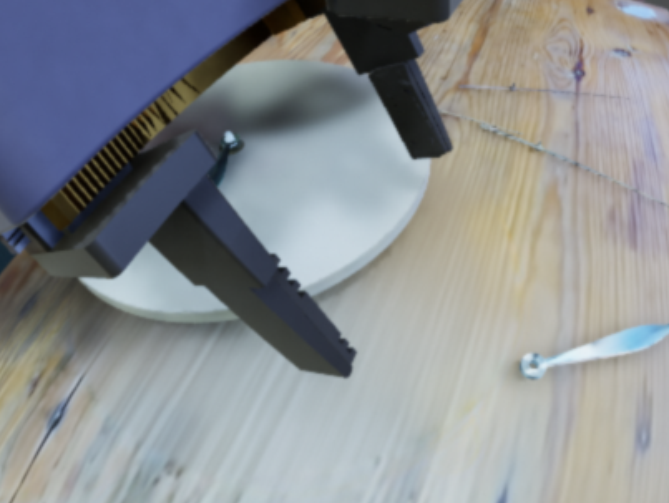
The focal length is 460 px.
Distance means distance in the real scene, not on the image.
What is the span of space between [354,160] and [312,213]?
0.04 m

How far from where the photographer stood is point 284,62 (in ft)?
0.97

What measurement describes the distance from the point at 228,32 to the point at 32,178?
1.50 inches

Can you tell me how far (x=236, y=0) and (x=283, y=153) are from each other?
6.27 inches

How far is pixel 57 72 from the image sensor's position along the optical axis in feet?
0.15

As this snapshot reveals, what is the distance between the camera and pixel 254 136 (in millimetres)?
239

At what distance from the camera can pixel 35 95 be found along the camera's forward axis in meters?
0.04

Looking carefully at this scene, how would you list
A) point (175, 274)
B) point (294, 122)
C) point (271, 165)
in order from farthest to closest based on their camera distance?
point (294, 122) > point (271, 165) > point (175, 274)

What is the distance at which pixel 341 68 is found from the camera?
0.926 feet

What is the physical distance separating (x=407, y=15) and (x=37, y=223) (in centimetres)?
7.2

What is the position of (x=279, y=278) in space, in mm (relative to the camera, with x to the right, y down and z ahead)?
(-11, 5, 95)

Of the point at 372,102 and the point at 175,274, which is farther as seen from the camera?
the point at 372,102

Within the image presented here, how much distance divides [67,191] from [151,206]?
17 mm

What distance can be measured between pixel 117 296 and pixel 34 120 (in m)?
0.15

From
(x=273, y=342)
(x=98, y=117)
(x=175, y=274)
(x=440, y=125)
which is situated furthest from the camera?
(x=175, y=274)

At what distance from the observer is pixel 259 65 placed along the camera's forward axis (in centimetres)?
29.6

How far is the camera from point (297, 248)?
0.607 feet

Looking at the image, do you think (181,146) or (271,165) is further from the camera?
(271,165)

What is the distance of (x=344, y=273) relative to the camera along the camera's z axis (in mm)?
178

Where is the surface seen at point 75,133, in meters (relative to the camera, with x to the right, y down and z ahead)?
(-0.031, -0.014, 0.049)

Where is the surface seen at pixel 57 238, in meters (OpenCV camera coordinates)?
(-0.047, -0.002, 0.069)

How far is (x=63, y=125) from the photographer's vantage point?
0.157ft

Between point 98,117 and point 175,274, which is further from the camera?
point 175,274
